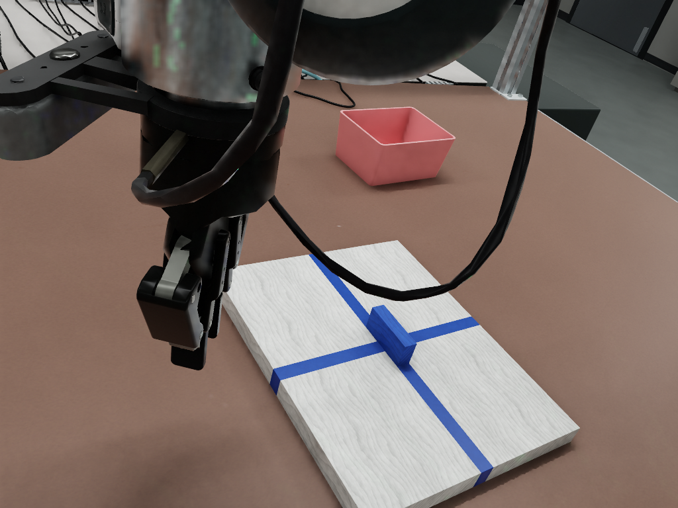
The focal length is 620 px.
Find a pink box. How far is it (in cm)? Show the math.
Position in the image: (387, 149)
Edges: (335, 149), (452, 143)
Size in the image = sqrt((452 - 335)^2 + (149 - 143)^2) = 117 px
Real size ≈ 17.4 cm
Depth = focal length * real size / size in the image = 620 * 17.4 / 117 = 92.2 cm
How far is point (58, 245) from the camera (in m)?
0.636
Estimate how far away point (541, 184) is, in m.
1.032
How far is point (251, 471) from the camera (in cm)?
47.5
